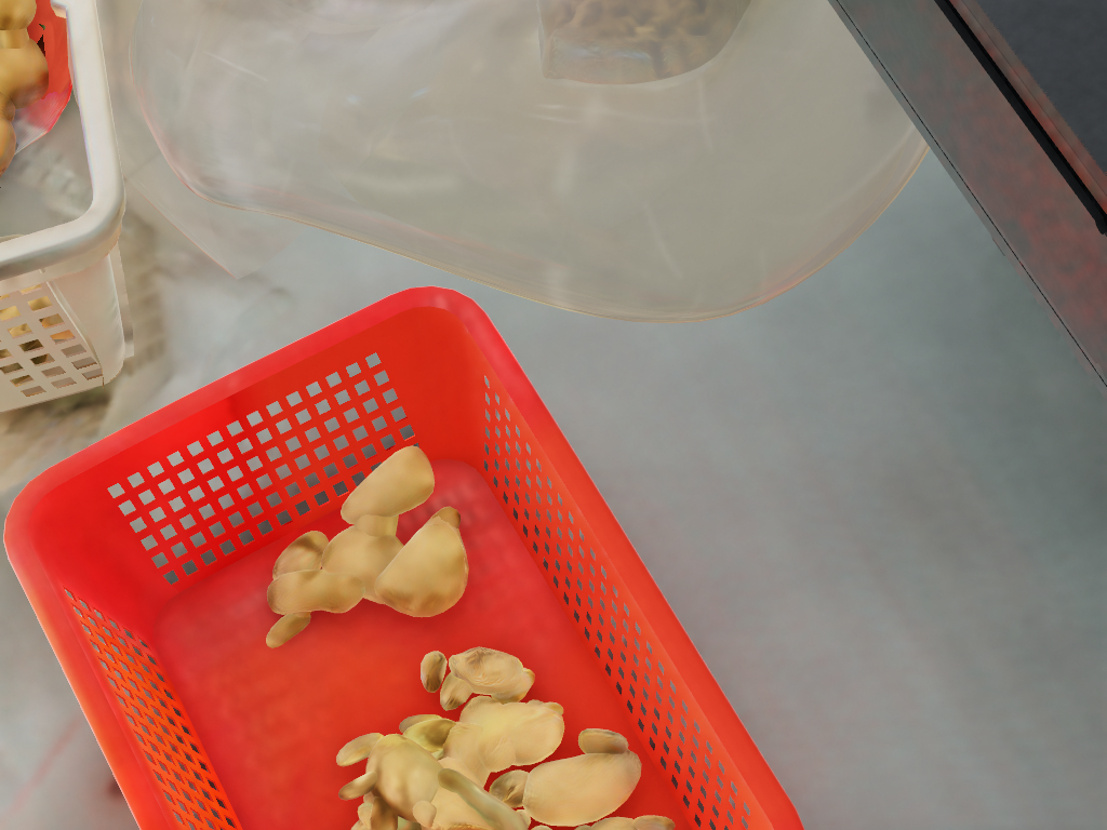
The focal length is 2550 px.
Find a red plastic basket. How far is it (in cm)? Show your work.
Position in the image: (365, 678)
Edges: (124, 797), (632, 543)
Size in the image = √((632 - 124)² + (797 - 543)²) = 568 px
Real size ≈ 23.5 cm
Depth = focal length × real size / size in the image = 2550 × 23.5 / 568 = 105.5 cm
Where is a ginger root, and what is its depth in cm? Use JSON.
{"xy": [434, 569], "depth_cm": 113.2}
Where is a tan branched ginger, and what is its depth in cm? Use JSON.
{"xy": [388, 774], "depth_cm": 109.7}
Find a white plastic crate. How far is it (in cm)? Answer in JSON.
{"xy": [79, 203], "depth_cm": 135.0}
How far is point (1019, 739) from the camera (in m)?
1.105
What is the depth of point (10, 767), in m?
1.188
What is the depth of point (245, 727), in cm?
116.6
